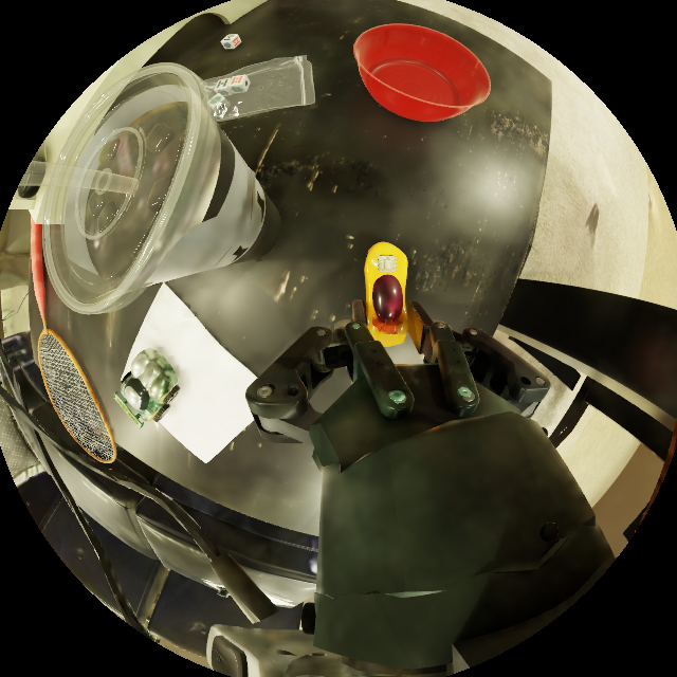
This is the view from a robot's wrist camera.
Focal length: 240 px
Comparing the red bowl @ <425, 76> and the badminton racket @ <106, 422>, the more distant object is the badminton racket.
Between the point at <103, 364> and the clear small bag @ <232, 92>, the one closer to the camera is the clear small bag @ <232, 92>.
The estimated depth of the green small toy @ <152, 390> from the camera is 19.4 cm.
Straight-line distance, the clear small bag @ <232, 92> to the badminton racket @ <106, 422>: 47.7 cm.
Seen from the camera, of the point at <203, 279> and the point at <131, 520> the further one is the point at <131, 520>.
